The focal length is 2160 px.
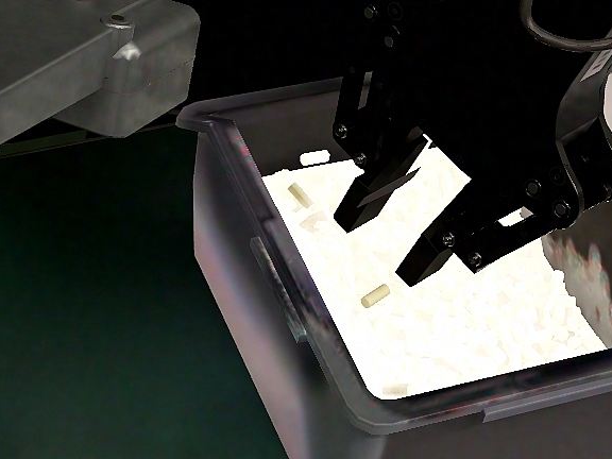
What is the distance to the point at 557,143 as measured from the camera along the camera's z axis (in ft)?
1.951

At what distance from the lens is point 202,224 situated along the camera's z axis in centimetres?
74.1

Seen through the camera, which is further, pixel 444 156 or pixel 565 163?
pixel 444 156

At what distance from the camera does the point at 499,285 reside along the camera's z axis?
734 millimetres

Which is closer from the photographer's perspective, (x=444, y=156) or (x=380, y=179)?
(x=380, y=179)

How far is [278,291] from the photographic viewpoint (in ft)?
2.158

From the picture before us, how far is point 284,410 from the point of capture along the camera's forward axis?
70.0 centimetres

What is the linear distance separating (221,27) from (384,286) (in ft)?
1.857

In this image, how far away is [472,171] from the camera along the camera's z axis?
0.618 meters

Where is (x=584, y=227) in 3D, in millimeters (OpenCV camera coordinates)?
(95, -1, 735)

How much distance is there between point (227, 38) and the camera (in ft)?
4.110

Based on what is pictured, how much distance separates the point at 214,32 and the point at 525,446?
2.000ft

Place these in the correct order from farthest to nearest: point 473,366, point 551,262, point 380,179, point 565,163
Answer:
1. point 551,262
2. point 473,366
3. point 380,179
4. point 565,163

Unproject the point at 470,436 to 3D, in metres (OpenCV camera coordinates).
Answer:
(0.051, 0.064, 0.666)

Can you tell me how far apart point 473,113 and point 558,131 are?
0.091 feet

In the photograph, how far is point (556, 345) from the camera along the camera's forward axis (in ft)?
2.358

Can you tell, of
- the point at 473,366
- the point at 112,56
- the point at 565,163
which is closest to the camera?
the point at 112,56

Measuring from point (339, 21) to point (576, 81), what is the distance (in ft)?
2.295

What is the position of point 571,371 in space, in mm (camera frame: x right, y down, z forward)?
(80, 43, 652)

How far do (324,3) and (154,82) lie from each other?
2.518 feet

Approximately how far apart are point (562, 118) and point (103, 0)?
0.457 feet

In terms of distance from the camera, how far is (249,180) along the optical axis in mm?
681

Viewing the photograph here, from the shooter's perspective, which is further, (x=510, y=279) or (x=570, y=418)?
(x=510, y=279)
